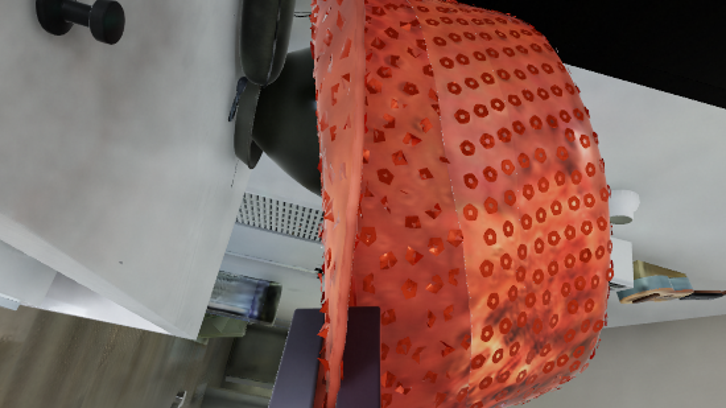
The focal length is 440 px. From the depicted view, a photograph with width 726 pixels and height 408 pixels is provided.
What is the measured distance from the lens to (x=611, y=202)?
1075mm

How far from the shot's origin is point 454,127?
127 millimetres

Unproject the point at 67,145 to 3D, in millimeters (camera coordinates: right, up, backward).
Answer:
(-129, 26, -196)

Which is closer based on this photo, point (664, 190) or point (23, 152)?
point (23, 152)

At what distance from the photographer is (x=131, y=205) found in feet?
0.922

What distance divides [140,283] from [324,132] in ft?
0.961

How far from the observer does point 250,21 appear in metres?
0.403

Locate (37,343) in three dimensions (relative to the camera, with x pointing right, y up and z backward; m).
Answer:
(-1.018, -0.438, -1.413)

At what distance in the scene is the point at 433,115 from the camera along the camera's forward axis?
126 millimetres

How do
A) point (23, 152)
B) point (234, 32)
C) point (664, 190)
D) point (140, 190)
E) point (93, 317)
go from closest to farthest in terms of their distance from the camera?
point (23, 152) → point (140, 190) → point (234, 32) → point (93, 317) → point (664, 190)

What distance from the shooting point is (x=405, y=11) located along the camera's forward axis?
14.8 centimetres

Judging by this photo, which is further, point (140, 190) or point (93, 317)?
point (93, 317)

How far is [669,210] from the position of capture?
3.681 ft

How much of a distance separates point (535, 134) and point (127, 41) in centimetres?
20.2

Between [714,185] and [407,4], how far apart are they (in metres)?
1.134

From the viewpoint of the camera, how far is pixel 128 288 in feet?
1.031

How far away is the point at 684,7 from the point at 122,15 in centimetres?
38.4

